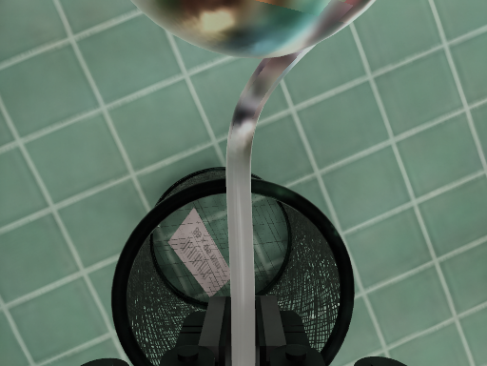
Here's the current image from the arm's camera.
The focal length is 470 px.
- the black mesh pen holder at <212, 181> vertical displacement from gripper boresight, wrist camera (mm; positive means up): +44
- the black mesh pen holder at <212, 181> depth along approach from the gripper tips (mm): 28
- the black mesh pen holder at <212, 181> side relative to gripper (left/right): left
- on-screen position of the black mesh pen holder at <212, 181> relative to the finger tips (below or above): above
